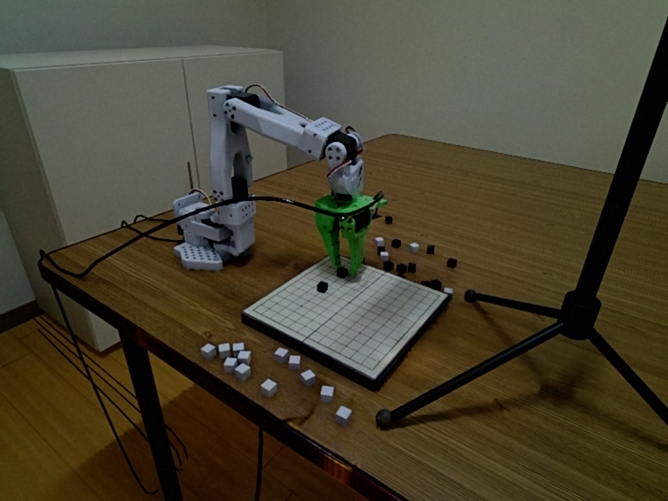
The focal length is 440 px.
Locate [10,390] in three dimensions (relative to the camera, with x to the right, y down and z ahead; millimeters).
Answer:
(-1043, 449, 1400)

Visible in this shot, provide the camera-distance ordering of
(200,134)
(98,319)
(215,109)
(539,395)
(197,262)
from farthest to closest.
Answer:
(200,134), (98,319), (197,262), (215,109), (539,395)

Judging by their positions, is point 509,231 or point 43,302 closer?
point 509,231

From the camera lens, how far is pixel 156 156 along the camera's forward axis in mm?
1454

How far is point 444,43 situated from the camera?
179.3 centimetres

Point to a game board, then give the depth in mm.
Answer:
(376, 309), 531 mm

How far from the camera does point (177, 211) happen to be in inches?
25.71

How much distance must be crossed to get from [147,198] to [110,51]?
577mm

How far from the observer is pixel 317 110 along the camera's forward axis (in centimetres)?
228.9

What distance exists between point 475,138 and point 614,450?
1.664 metres

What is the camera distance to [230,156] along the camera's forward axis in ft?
1.829

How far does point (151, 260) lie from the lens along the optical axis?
0.656 m

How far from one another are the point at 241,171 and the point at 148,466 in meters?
0.971

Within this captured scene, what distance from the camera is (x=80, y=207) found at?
129.8cm

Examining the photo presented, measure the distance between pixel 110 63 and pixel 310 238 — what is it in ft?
3.182

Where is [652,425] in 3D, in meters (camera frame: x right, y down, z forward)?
(0.297, 0.163, 0.405)

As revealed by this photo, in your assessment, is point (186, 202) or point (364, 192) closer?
point (186, 202)

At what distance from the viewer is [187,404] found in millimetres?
1361
